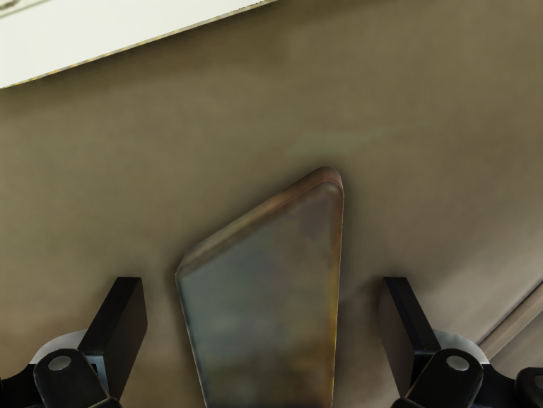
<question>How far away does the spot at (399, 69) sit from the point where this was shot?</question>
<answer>approximately 131 mm</answer>
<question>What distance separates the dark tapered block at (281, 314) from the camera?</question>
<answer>approximately 150 mm</answer>
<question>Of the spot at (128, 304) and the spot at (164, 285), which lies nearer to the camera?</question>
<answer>the spot at (128, 304)</answer>
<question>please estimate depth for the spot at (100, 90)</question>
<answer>approximately 140 mm</answer>
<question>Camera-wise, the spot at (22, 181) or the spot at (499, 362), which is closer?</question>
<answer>the spot at (22, 181)</answer>
